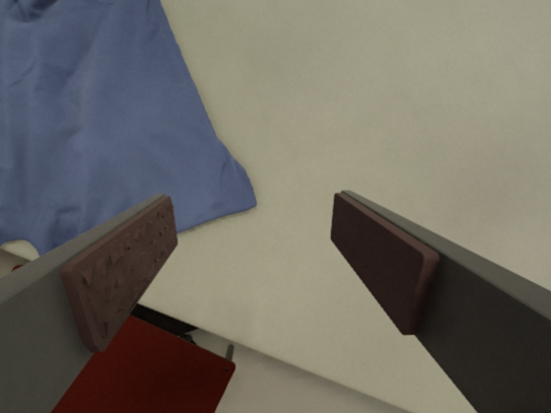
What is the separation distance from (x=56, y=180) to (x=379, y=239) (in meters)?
0.41

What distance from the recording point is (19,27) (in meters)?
0.34

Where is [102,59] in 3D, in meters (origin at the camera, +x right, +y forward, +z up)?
(-0.227, 0.351, 0.185)

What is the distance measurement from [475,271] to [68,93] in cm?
47.0

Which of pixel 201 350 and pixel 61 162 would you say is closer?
pixel 61 162

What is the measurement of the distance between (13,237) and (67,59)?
24.9 cm

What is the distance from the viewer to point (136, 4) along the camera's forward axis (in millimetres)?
379

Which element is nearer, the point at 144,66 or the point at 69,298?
the point at 69,298

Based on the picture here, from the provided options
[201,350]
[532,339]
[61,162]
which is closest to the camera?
[532,339]

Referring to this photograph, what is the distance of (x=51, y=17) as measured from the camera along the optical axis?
1.156 feet

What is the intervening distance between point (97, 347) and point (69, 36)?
1.510 feet

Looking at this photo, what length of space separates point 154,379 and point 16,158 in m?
0.51

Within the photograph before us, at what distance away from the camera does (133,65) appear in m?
0.36

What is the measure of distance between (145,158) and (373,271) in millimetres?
351

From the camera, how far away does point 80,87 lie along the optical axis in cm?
34.9

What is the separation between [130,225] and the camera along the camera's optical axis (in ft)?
0.20

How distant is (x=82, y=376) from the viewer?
50.6cm

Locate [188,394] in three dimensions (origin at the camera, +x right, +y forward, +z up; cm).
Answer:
(-20.6, 52.0, -45.0)

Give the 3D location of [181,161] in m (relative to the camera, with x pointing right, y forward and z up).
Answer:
(-0.129, 0.345, 0.053)

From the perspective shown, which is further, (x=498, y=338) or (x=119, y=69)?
(x=119, y=69)

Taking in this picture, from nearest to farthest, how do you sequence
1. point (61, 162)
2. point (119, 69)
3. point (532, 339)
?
point (532, 339)
point (61, 162)
point (119, 69)

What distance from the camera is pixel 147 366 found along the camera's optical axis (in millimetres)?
523

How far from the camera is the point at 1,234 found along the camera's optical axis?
309 millimetres
